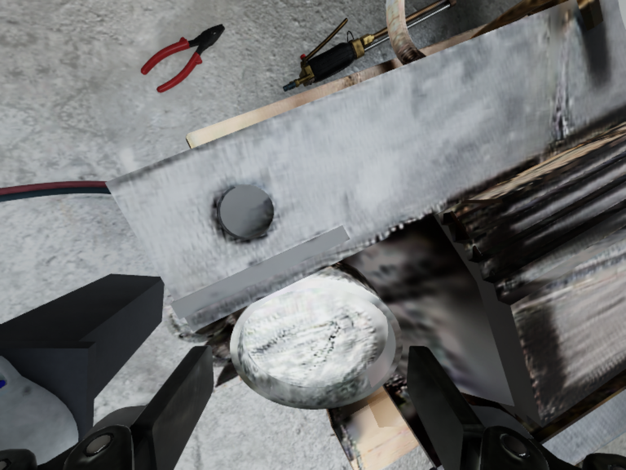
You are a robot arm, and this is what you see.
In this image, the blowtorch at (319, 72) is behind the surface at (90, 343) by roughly 312 millimetres.
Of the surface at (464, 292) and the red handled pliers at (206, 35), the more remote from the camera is the red handled pliers at (206, 35).
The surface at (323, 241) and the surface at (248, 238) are 20 millimetres apart.
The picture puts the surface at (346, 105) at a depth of 61 millimetres.
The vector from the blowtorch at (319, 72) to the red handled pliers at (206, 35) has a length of 261 millimetres.
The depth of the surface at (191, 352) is 92 millimetres.
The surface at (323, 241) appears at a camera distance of 65 millimetres.
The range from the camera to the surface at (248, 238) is 63 millimetres.
